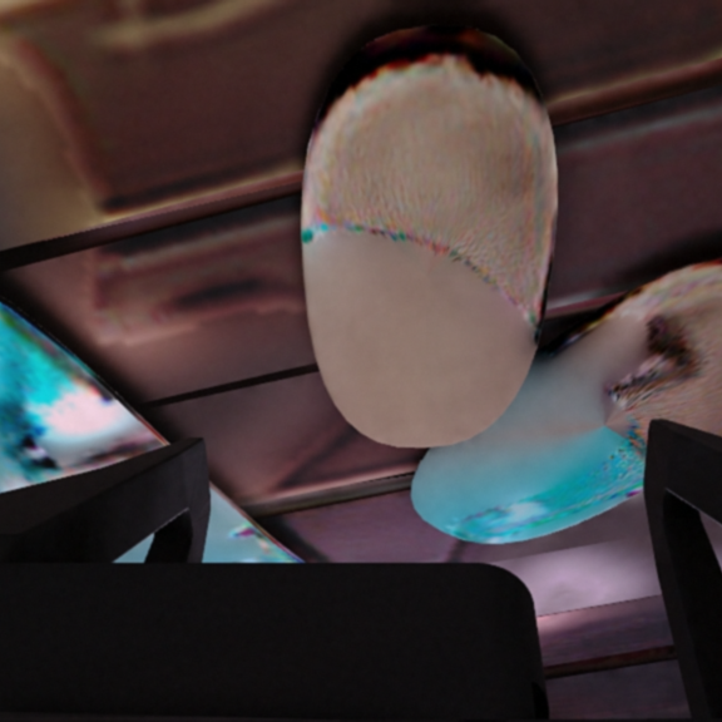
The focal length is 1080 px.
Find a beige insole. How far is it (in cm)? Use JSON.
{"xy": [466, 212], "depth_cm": 24.2}
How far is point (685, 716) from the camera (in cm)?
47.7
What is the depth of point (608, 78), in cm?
22.8
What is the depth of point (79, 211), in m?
0.248
